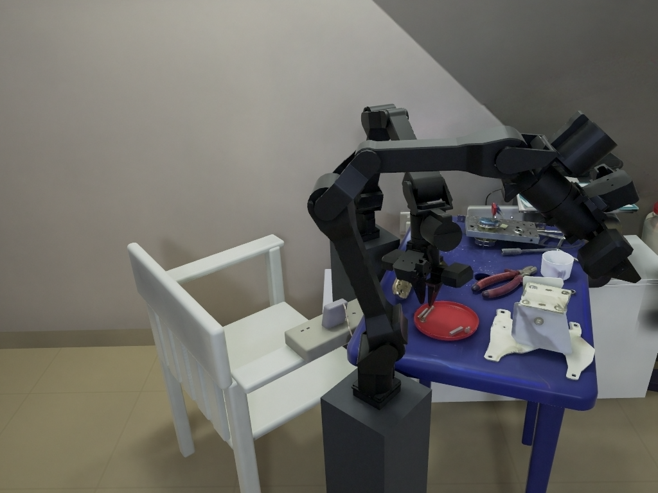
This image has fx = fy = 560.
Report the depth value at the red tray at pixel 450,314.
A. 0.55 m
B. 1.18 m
B

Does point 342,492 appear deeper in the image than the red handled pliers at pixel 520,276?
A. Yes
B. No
B

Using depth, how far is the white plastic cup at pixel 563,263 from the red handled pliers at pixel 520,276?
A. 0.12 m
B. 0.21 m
A

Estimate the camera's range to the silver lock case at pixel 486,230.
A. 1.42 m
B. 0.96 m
A

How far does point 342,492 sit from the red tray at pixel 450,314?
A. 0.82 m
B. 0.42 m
B

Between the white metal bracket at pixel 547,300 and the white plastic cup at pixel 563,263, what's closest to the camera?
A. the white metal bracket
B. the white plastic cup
A

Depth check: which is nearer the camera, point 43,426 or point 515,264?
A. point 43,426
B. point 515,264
B

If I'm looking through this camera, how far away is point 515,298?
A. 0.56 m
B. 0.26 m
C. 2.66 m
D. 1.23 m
D

